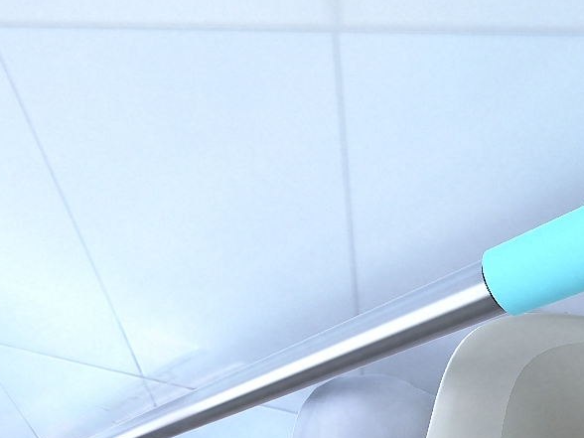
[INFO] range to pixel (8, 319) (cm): 51.5
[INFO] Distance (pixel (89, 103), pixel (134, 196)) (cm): 6.2
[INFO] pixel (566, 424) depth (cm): 27.1
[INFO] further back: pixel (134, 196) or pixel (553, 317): pixel (134, 196)
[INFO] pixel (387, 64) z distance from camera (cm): 24.9
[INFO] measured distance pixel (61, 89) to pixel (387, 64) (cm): 18.9
